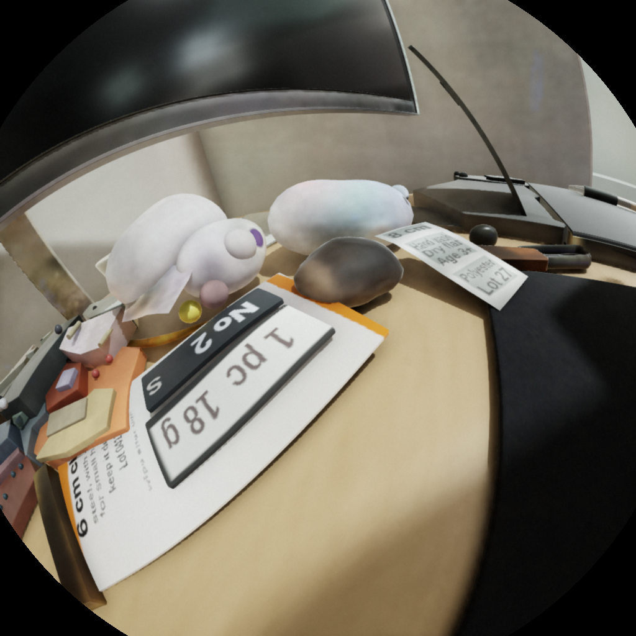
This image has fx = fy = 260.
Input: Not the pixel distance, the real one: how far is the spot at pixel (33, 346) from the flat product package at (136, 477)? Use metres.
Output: 0.236
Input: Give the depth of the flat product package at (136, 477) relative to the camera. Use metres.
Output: 0.045
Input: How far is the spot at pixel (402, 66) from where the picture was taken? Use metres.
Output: 0.163
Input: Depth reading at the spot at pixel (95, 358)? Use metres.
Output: 0.085
